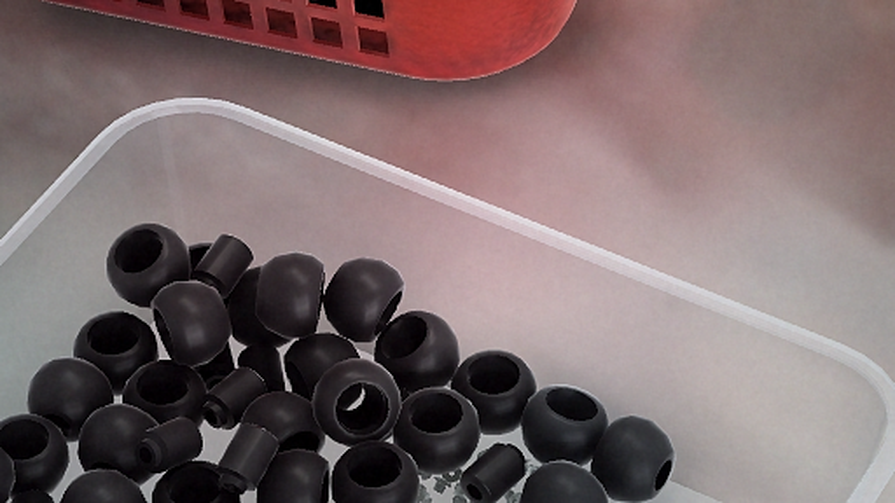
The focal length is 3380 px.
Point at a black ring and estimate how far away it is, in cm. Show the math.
Location: (140, 269)
Edges: (113, 288), (179, 237)
Size in pixels = √((179 − 113)² + (288 − 237)²) = 83 px
Real size ≈ 1.7 cm
Depth = focal length × real size ÷ size in pixels = 3380 × 1.7 ÷ 83 = 69.2 cm
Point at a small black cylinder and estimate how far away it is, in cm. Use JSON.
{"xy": [481, 479], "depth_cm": 67.2}
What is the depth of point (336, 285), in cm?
69.3
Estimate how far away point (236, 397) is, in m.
0.686
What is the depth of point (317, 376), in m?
0.688
